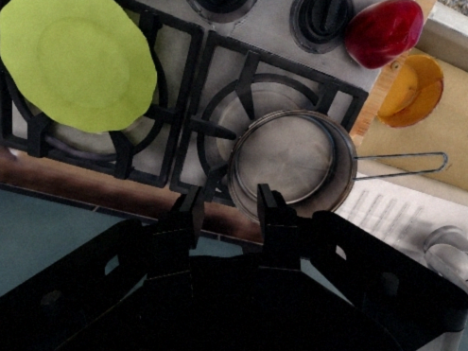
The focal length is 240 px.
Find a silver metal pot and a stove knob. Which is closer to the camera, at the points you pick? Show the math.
Silver metal pot: at (317, 143), depth ≈ 20.1 cm
Stove knob: at (324, 17), depth ≈ 16.5 cm
Depths: 16.5 < 20.1
Closer to the camera: stove knob
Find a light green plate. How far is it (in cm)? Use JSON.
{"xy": [95, 69], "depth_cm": 16.4}
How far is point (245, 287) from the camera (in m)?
0.07
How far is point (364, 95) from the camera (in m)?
0.20
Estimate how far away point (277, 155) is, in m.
0.20
